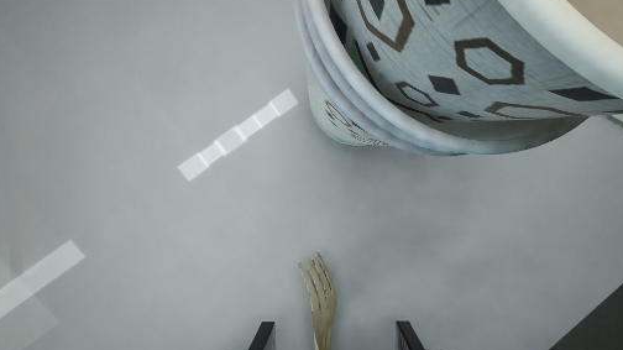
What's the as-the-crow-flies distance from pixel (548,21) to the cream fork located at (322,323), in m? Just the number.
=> 0.190
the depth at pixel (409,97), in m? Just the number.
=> 0.073
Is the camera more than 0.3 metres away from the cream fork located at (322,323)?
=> no
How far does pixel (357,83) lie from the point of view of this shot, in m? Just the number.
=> 0.071
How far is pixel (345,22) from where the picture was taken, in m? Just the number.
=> 0.075
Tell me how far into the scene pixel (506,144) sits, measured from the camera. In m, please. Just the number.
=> 0.074
